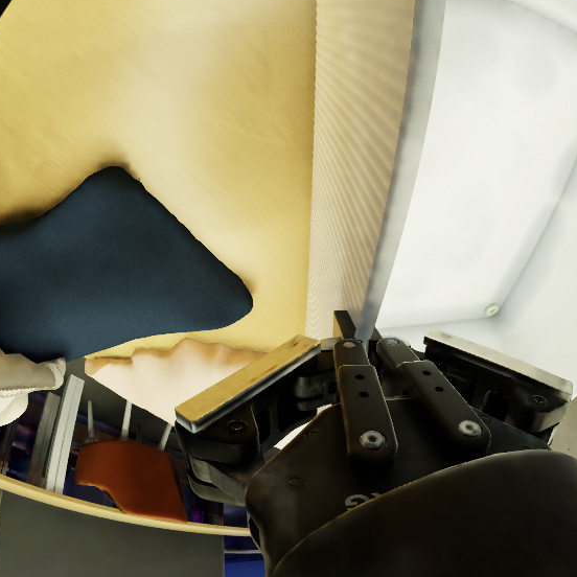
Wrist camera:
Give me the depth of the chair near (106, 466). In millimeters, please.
~1518 mm
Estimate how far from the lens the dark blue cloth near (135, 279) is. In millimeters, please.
~259 mm
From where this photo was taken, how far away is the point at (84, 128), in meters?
~0.211 m
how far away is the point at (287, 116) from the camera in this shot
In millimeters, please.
~231 mm
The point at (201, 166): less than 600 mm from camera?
yep
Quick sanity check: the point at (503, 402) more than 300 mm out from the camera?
nope
